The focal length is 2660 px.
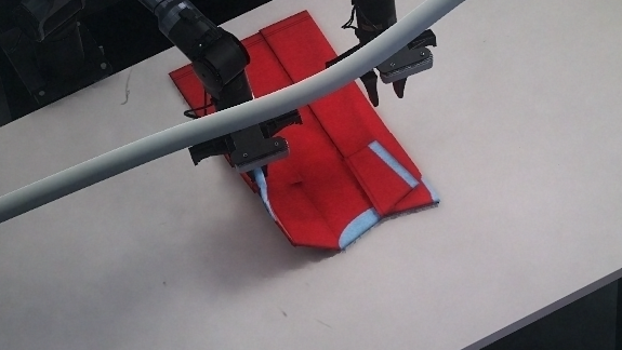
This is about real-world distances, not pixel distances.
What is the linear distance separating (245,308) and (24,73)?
1.773 ft

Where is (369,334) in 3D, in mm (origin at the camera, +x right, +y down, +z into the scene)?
(83, 226, 3762)

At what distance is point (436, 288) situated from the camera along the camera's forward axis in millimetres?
3798

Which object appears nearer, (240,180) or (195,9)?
(195,9)

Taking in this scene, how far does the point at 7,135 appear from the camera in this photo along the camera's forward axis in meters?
4.013

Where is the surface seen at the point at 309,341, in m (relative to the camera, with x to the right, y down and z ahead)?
(-0.002, 0.237, 3.761)

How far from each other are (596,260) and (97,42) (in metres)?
0.955

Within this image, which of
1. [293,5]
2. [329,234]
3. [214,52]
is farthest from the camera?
[293,5]

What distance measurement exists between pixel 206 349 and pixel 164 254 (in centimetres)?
17.8

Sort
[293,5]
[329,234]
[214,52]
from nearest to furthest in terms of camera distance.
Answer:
[214,52], [329,234], [293,5]

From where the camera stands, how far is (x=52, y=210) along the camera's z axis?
3926 mm

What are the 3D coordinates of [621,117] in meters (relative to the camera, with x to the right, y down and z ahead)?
(0.462, -0.086, 3.953)

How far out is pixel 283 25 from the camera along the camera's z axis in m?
4.088

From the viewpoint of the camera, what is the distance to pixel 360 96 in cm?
399.7

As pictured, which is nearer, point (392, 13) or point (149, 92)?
point (392, 13)

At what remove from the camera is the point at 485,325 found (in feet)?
12.325

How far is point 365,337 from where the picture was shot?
3.759 meters

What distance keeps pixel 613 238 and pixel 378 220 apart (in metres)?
0.342

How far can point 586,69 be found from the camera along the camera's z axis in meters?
4.009

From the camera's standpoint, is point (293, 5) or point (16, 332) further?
point (293, 5)

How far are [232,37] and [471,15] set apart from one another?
581mm

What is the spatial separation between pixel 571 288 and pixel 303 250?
392mm

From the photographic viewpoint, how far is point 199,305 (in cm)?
381.0
